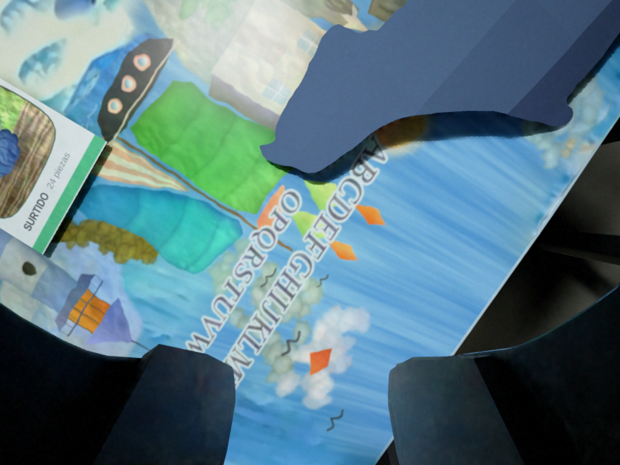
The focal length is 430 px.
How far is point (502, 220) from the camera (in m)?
0.276
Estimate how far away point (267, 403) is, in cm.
28.9
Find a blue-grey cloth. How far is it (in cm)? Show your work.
Location: (531, 61)
Endpoints: (288, 100), (615, 38)
Size in pixels = sqrt((615 - 288)**2 + (100 - 38)**2) = 333 px
True size ~ 19.5 cm
Depth = focal length * true size / size in pixels = 430 * 19.5 / 333 = 25.2 cm
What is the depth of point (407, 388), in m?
0.084
